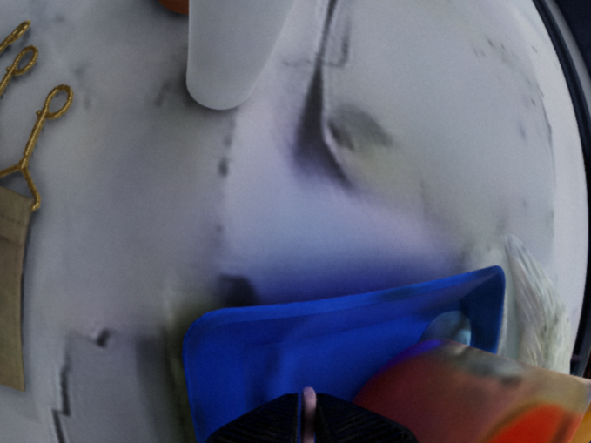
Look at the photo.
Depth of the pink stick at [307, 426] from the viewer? Estimated at 8.9 cm.
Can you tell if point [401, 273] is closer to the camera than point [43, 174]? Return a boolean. False
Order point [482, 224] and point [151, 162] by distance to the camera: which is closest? Point [151, 162] is closest.
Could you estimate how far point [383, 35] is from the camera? Maybe 17.2 cm.
